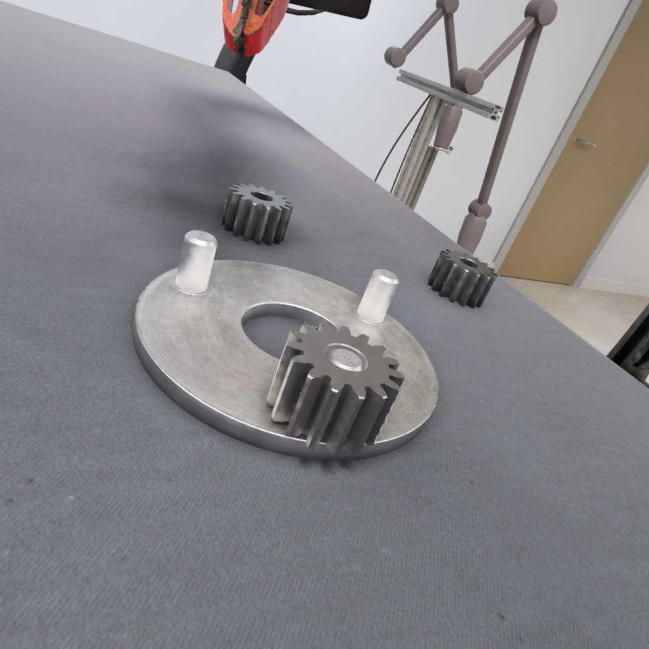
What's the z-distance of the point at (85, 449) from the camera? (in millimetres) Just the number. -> 148
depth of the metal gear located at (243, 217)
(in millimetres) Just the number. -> 316
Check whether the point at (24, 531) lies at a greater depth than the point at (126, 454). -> no
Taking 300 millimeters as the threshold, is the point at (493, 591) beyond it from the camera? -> no
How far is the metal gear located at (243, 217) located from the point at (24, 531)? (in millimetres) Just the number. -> 227
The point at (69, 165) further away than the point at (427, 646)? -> yes
